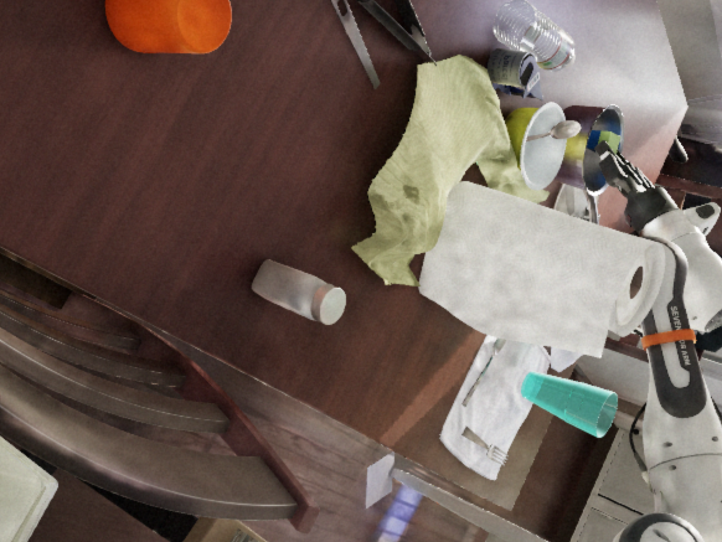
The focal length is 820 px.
Input: What's the camera's distance to the paper towel roll at (x=527, y=247) in centimeters? Digits only.
Output: 105.7
Input: Quick check: how far is the yellow-green cloth at (x=441, y=119) from the dark utensil at (x=406, y=10) in centimeters? Digits only.
Output: 14.0
Input: Estimate depth: the dark utensil at (x=406, y=10). Measure in centimeters. Digits only.
Output: 97.9
Input: How much extra depth does the white cloth napkin at (x=481, y=414) have over the yellow-green cloth at (x=441, y=119) in centimeters? Digits only.
Output: 42.6
Input: Which is farther out, pixel (x=472, y=70) or pixel (x=117, y=537)?
Output: pixel (x=117, y=537)
